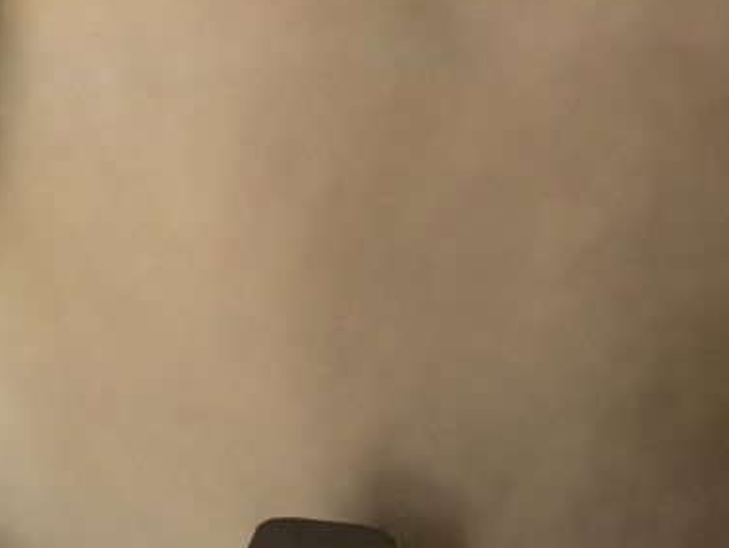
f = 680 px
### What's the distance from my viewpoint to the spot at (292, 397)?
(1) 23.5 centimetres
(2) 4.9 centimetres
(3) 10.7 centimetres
3

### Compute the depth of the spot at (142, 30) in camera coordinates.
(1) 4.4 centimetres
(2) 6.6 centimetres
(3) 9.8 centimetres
3

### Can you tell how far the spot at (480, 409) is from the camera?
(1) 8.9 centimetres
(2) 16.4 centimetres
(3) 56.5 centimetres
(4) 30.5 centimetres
1

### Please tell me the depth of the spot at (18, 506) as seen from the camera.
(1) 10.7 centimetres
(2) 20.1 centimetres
2

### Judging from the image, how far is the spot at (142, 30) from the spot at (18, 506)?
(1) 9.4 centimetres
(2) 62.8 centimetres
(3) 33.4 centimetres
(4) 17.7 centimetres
4

